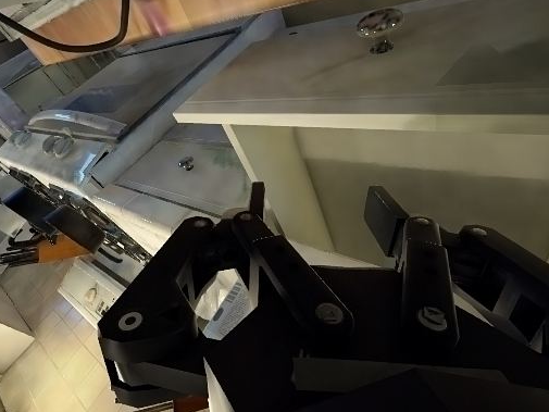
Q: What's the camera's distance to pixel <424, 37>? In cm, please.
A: Around 21 cm.
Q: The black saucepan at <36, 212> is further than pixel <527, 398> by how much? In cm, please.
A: Around 88 cm.
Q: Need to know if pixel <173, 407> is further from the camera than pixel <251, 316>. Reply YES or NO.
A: YES.
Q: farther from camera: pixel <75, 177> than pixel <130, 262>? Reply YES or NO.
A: NO.
